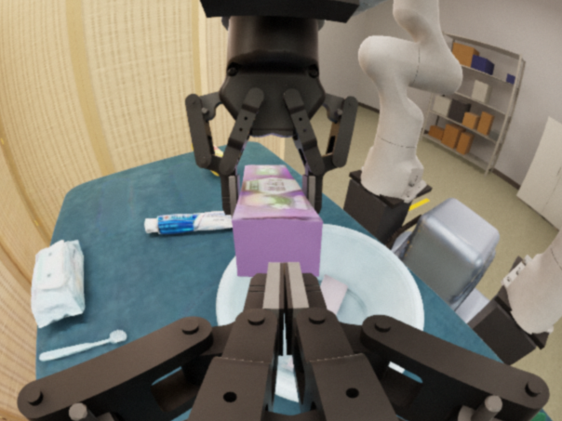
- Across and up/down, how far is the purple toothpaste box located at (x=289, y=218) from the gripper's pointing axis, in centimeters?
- Right: 0.4 cm, up: 1.8 cm
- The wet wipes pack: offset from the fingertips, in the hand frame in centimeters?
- Left: 36.5 cm, down: 11.9 cm, forward: 17.0 cm
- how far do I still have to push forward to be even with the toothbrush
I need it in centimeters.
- 12.7 cm
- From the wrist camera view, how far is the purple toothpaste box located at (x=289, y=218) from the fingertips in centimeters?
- 5.2 cm
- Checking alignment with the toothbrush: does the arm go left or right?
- Left
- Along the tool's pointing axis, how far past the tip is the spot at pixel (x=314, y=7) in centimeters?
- 4.1 cm
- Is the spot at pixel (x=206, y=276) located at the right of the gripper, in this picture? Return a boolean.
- False
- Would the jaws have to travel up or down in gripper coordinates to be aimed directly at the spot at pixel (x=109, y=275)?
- Down
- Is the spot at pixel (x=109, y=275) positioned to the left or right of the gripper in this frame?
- Left
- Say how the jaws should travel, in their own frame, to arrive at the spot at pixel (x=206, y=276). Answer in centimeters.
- Left: 12.5 cm, down: 14.4 cm, forward: 26.4 cm
